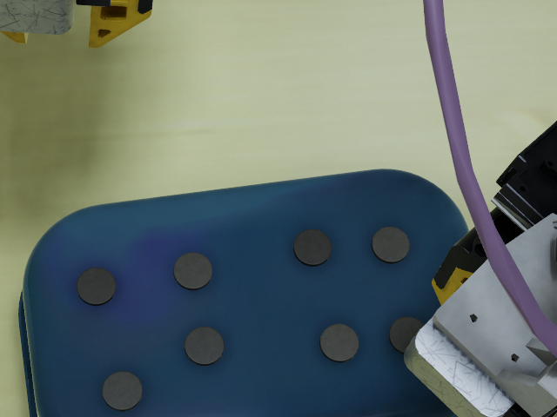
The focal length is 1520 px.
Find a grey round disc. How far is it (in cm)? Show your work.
Location: (129, 387)
Opposite edges: (107, 376), (136, 405)
Apparent span = sqrt((136 - 107)^2 + (405 - 376)^2) = 41 px
Physical span: about 2.0 cm
Distance from the camera = focal length * physical span / apparent span = 1520 * 2.0 / 41 = 74.1 cm
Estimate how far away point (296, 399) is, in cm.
73.0
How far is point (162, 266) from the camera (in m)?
0.749
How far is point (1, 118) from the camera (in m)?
0.853
